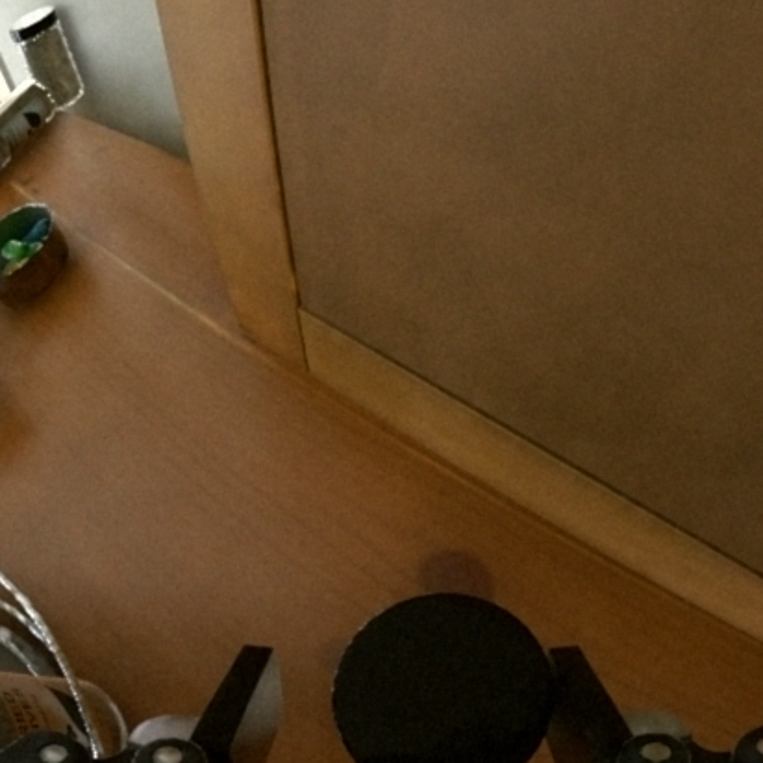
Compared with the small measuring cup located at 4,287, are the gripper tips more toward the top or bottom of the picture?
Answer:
Bottom
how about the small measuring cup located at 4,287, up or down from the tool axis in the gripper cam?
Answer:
Up
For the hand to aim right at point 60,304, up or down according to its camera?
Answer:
Up
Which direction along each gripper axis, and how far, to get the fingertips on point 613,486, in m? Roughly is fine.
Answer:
Right: 0.07 metres; up: 0.03 metres; forward: 0.05 metres
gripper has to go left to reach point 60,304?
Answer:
Yes
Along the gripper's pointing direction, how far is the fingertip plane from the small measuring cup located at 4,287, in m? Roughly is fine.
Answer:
0.13 metres
